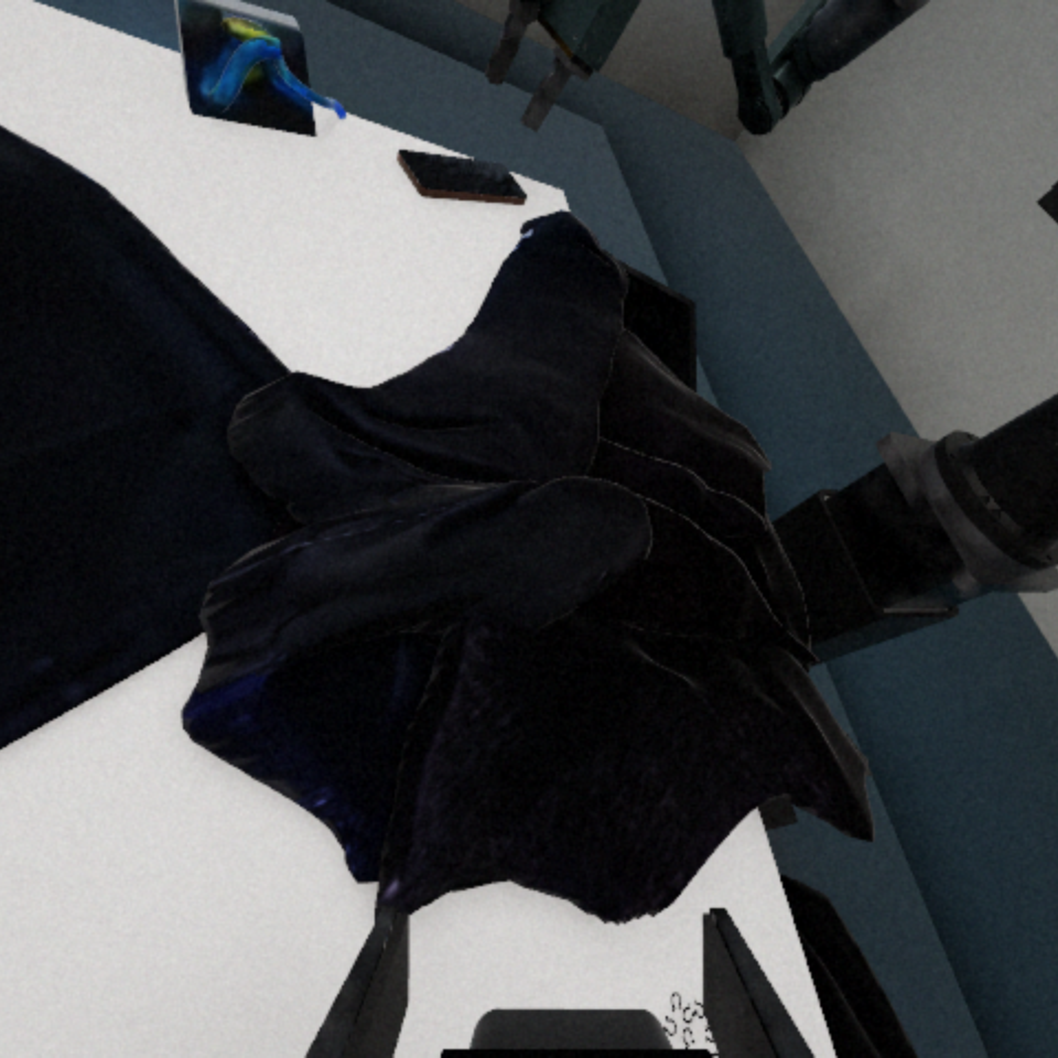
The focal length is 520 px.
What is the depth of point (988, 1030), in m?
1.213
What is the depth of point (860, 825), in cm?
32.0
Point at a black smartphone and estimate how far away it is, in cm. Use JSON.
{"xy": [430, 168], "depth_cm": 63.8}
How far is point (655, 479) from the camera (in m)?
0.429
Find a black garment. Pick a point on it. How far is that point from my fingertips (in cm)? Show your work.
Where the fingertips would meet: at (554, 956), depth: about 13.3 cm
Black garment: at (490, 624), depth: about 28.6 cm
Ahead = object depth - fingertip depth = 28.6 - 13.3 = 15.3 cm
Right of the fingertips: about -3.1 cm
Down from the fingertips: about -5.7 cm
Total distance = sqrt(ahead^2 + right^2 + down^2) = sqrt(15.3^2 + (-3.1)^2 + (-5.7)^2) = 16.6 cm
